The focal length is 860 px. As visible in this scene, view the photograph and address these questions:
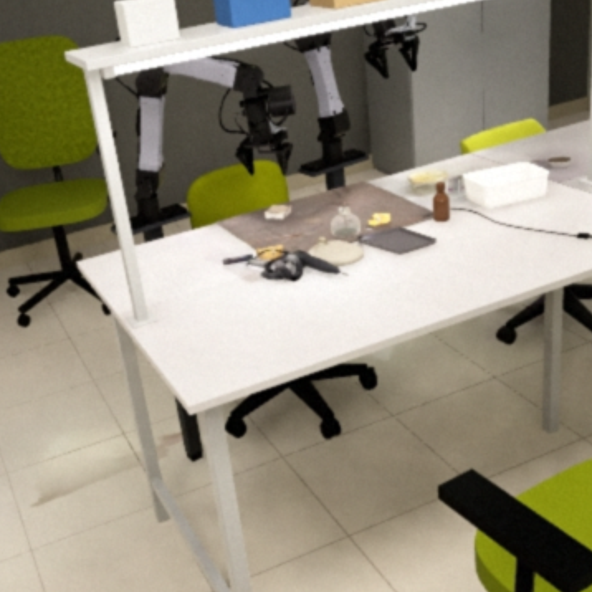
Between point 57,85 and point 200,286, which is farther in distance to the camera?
point 57,85

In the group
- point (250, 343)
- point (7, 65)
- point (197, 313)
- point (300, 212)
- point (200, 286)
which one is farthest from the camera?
point (7, 65)

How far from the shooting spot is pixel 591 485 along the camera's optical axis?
164.4 centimetres

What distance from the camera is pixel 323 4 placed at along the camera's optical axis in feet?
5.793

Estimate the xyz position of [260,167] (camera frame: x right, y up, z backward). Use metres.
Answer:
(-0.119, 0.422, -2.818)

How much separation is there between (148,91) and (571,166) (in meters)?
1.164

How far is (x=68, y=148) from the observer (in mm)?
3803

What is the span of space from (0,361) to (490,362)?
1.891m

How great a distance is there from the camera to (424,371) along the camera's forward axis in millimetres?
2990

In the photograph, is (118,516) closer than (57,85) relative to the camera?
Yes

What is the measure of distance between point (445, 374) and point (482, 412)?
25.6 centimetres

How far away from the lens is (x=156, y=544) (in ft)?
7.585

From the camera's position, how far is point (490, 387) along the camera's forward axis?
2.856 meters

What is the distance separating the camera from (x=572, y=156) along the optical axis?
247.1 centimetres

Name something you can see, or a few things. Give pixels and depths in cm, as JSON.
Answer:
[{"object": "white container", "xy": [486, 192], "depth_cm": 215.1}, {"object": "black handpiece", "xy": [276, 265], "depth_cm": 193.4}, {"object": "dark tray", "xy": [405, 243], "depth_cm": 201.4}]

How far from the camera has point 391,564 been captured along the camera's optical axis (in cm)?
216.9

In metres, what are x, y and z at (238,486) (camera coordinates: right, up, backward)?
(-0.169, -0.561, -2.506)

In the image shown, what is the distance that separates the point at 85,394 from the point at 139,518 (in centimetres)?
78.0
